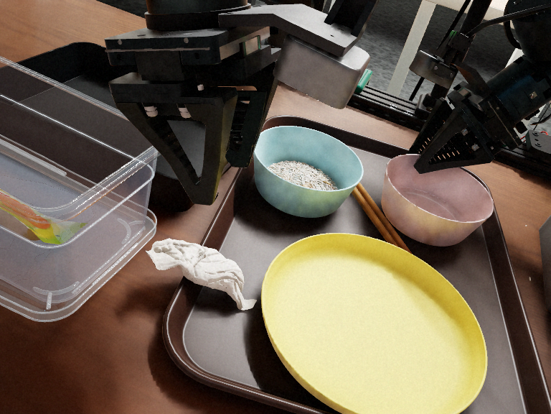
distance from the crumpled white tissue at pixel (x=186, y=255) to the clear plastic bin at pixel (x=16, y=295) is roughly 125 millimeters
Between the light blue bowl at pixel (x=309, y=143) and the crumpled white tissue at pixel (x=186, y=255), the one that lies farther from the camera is the light blue bowl.
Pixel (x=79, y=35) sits 721 millimeters from the camera.
